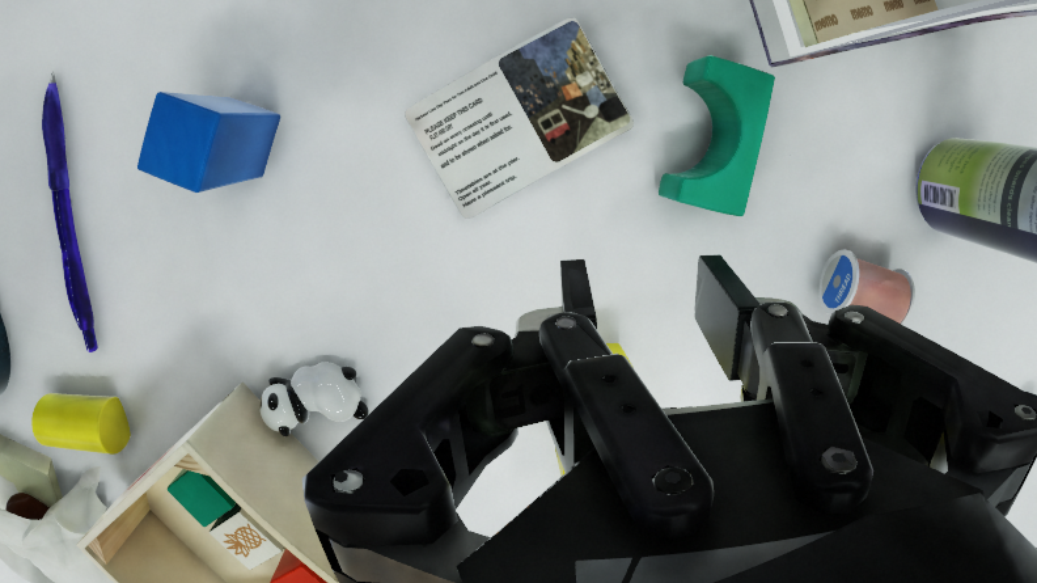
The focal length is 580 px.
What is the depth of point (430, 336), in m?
0.255
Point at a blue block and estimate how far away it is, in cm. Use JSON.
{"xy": [178, 156], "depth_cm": 16.9}
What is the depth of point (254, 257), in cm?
23.9
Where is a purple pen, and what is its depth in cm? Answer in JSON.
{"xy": [54, 146], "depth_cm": 20.6}
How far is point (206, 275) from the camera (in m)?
0.239
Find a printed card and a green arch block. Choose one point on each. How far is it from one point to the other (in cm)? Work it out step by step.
Printed card: at (479, 140), depth ~ 23.7 cm
Green arch block: at (731, 151), depth ~ 22.4 cm
Offset across the image ~ 10.3 cm
Depth offset = 23.7 - 22.4 = 1.3 cm
Total distance = sqrt(offset across the image**2 + depth offset**2) = sqrt(10.3**2 + 1.3**2) = 10.4 cm
